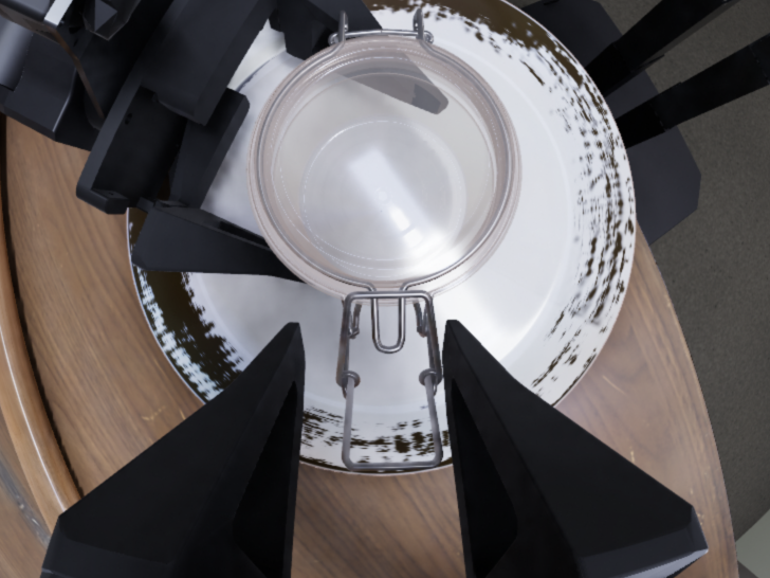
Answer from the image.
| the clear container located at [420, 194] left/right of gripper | right |
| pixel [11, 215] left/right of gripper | left |
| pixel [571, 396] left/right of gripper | right |
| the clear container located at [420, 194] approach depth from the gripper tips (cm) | 2.0 |
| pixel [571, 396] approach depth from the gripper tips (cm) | 5.5 |
